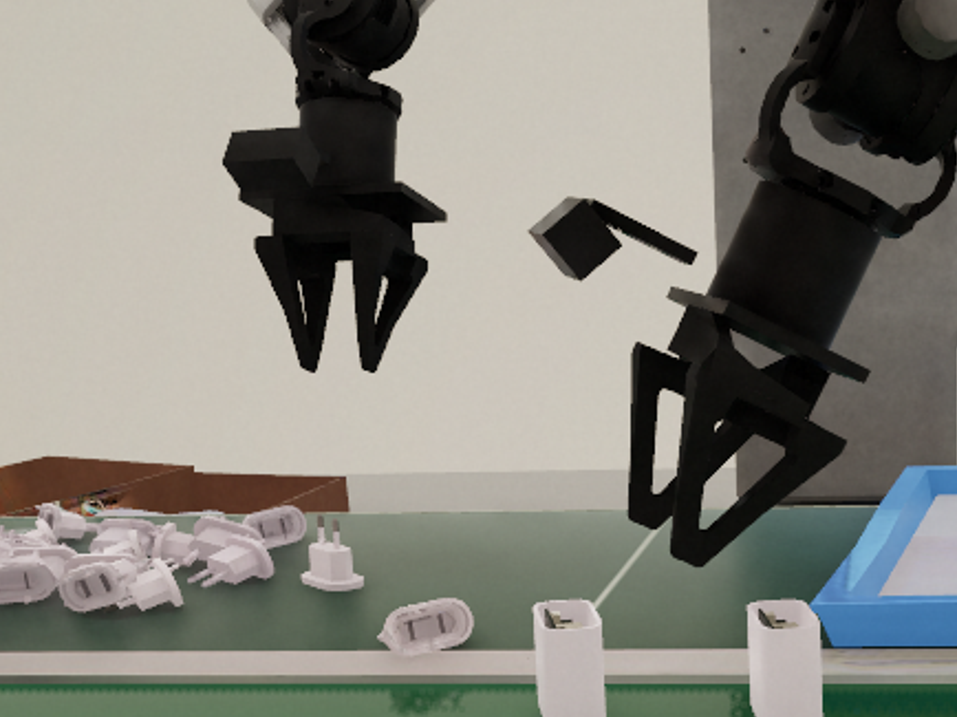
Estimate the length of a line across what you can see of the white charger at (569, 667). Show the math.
Physical size ≈ 3.1 cm
Edges: (535, 669), (604, 665)
Size in the image = √((604 − 535)² + (669 − 665)²) = 69 px
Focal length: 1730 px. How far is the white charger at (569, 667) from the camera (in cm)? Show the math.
Distance = focal length × physical size ÷ size in the image = 1730 × 3.1 ÷ 69 = 77.7 cm
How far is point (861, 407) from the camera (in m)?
1.269
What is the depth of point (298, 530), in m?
1.127
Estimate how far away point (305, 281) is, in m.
1.042
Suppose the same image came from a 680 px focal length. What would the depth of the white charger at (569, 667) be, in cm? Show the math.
Distance = focal length × physical size ÷ size in the image = 680 × 3.1 ÷ 69 = 30.6 cm
